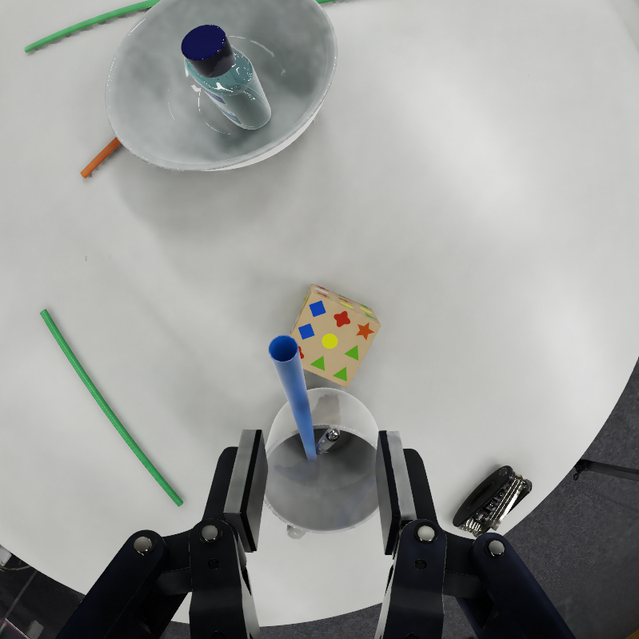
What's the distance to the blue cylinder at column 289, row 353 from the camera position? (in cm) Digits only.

11.2

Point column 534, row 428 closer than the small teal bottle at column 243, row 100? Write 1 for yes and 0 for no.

0

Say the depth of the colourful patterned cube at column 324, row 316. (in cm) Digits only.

25.6

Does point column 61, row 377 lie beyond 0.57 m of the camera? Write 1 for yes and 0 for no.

0

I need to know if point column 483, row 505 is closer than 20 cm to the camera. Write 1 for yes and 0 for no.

0

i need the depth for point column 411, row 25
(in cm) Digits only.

25.8

